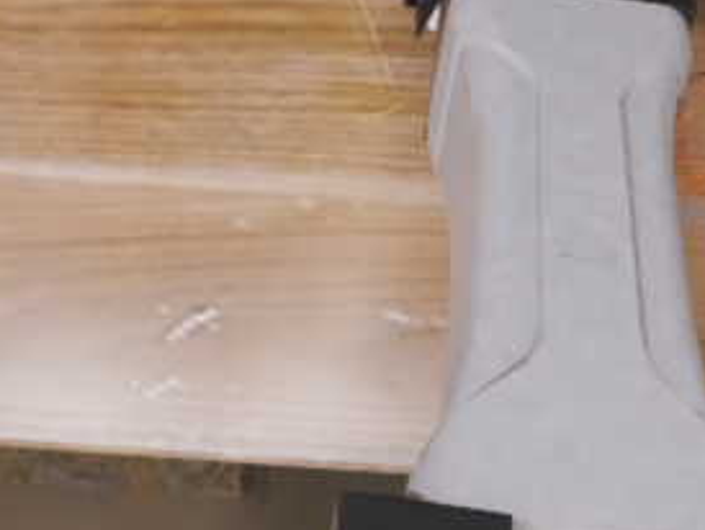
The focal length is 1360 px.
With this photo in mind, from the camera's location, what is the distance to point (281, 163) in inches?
21.96

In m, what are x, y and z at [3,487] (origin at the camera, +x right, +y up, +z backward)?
(-0.355, -0.226, -1.398)

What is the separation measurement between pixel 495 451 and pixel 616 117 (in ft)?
0.366

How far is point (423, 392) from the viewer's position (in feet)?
1.799

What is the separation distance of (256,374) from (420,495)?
316 millimetres

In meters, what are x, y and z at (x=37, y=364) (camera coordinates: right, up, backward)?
(-0.126, -0.039, -0.547)

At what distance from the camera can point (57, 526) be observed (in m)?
1.395

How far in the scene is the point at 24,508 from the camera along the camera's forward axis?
1397 millimetres

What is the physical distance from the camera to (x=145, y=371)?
547 millimetres

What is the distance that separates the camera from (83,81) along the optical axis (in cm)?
56.0

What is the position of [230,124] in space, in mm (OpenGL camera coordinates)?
(-50, 58, -559)

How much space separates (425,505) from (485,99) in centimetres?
13.1

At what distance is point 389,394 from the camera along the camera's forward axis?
0.548 meters

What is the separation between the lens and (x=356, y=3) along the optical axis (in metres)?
0.566

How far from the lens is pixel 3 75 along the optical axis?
560 mm

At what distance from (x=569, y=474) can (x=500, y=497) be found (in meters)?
0.014
